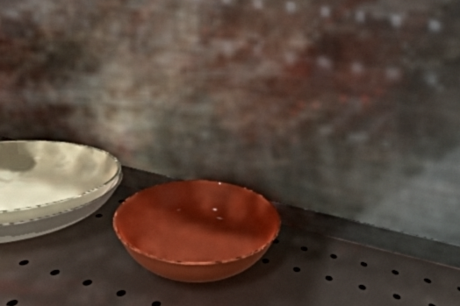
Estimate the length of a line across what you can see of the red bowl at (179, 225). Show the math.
True span: about 16.0 cm
Opposite edges: (115, 231), (279, 231)
Apparent span = 279 - 115 = 164 px
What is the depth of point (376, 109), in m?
0.395
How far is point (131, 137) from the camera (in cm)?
49.1
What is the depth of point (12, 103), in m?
0.524
